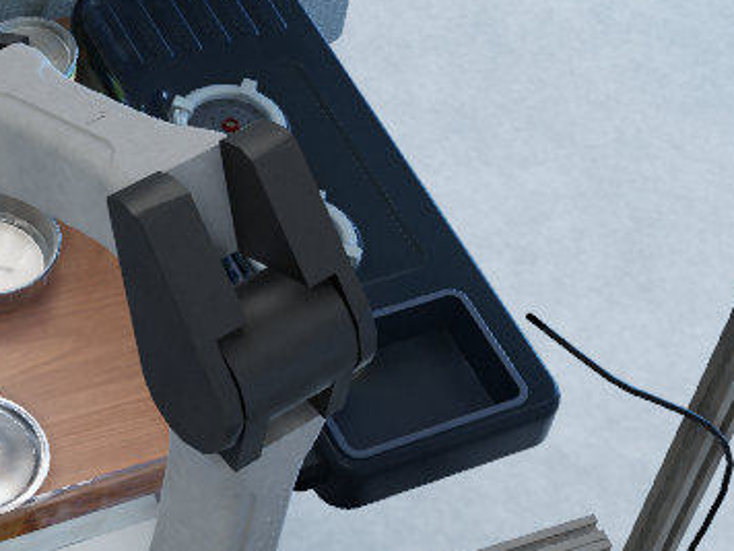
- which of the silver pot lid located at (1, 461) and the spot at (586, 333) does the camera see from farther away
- The spot at (586, 333).
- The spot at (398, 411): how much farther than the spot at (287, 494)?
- It's 0.39 m farther away.
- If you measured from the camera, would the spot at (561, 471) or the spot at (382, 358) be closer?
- the spot at (382, 358)
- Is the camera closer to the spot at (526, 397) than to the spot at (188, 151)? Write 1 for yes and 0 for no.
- 0
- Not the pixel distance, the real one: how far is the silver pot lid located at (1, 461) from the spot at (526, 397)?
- 0.34 m or so.
